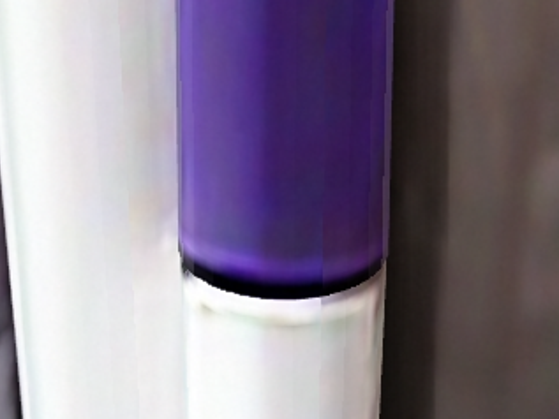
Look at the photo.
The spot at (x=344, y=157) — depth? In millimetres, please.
The camera is 85 millimetres from the spot at (x=344, y=157).

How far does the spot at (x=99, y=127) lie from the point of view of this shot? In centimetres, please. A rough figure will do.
It's roughly 9 centimetres from the lens.

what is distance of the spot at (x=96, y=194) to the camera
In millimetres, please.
The spot at (x=96, y=194) sits about 92 millimetres away.

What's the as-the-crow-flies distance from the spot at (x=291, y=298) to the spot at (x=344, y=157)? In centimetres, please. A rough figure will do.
roughly 1 centimetre

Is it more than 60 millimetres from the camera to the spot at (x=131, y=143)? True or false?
True

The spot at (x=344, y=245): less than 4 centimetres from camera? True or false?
False

